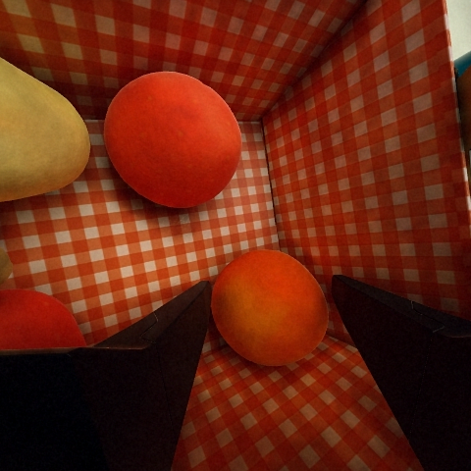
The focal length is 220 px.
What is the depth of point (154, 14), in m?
0.071
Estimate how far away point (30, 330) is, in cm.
6.2
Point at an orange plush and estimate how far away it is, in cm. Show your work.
Position in the image: (279, 298)
Opposite edges: (226, 265), (312, 351)
Size in pixels = √((312 - 226)² + (351 - 265)²) = 122 px
True size ≈ 5.5 cm
Depth = focal length × true size / size in pixels = 220 × 5.5 / 122 = 9.9 cm
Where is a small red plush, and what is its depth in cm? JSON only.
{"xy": [179, 137], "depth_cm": 7.0}
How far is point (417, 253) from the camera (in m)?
0.088
